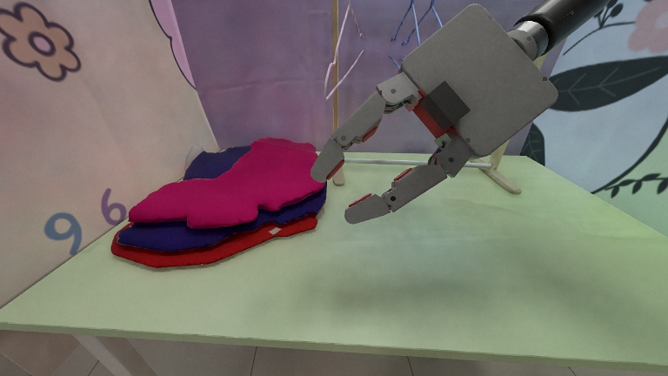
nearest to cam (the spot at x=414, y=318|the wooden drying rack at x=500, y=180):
spot at x=414, y=318
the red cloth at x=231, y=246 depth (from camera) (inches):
14.9
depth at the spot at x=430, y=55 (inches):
10.1
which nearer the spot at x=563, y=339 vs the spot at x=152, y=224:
spot at x=563, y=339
